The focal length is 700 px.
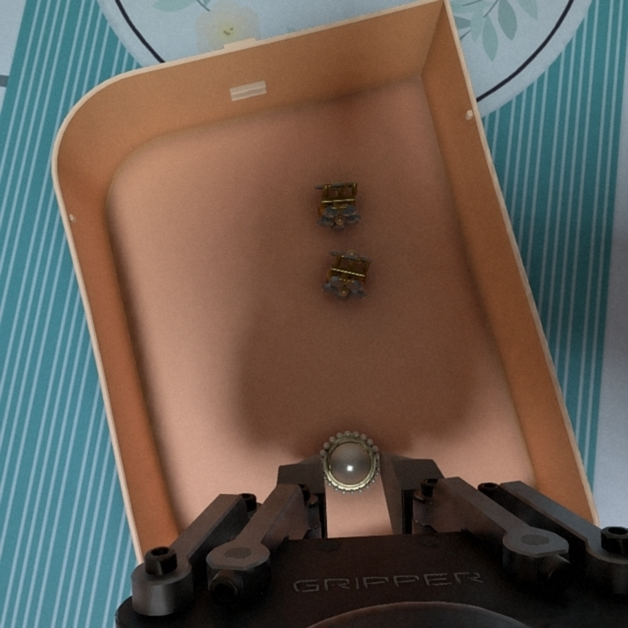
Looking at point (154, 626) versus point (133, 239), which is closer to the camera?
point (154, 626)

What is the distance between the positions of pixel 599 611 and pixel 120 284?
7.52 inches

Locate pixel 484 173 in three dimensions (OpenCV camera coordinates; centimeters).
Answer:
(5.3, -4.3, 21.6)

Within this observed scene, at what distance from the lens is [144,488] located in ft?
0.70

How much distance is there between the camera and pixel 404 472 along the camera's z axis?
187 millimetres

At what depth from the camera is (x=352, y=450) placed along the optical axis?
0.23 m

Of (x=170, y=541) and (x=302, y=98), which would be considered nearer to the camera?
(x=170, y=541)

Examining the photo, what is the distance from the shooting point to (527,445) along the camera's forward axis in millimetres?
241

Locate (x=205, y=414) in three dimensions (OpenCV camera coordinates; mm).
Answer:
(-38, 35, 245)

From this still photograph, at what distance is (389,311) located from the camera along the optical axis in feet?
0.82

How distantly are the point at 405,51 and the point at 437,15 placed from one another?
20 mm

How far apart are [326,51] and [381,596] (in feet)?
0.57

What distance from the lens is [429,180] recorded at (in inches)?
10.16

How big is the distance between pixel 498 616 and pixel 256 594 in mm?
44

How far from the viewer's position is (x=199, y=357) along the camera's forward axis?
248mm

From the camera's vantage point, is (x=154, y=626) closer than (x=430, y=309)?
Yes

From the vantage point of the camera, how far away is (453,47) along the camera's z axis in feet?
0.72
